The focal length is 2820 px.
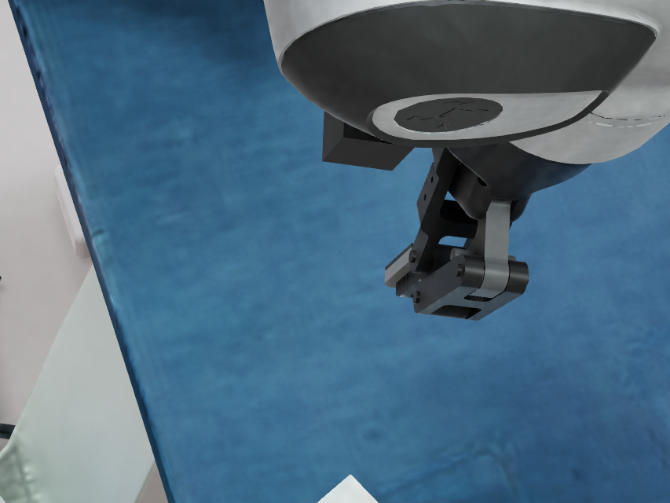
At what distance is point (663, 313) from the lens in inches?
48.67

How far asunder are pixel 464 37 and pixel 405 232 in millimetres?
450

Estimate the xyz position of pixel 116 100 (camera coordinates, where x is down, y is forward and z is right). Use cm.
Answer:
(-6.8, 128.5, -9.9)

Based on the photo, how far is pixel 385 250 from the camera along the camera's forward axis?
1.25 metres

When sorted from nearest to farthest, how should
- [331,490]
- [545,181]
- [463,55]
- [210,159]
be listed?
[463,55]
[545,181]
[331,490]
[210,159]

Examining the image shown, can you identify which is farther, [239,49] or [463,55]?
[239,49]

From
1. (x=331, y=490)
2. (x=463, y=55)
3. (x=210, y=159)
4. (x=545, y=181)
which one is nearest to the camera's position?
(x=463, y=55)

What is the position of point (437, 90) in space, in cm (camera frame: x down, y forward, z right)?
(-4.6, 81.5, 3.0)

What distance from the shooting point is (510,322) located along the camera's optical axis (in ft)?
4.04

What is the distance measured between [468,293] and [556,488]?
0.19m

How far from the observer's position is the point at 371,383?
3.978ft

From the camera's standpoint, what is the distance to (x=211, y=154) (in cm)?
127.1

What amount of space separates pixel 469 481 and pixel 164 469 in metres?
0.13

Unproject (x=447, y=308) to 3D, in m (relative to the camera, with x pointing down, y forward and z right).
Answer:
(0.021, 1.055, 0.042)

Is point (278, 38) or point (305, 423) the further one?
point (305, 423)

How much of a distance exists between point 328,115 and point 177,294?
11.37 inches

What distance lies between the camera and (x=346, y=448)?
1196mm

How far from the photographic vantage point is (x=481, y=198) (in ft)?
3.32

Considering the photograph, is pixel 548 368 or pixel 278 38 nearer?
pixel 278 38

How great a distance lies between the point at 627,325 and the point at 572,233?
52 mm

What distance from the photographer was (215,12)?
1313mm

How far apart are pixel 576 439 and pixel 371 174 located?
0.521 feet

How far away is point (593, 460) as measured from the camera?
1197 mm
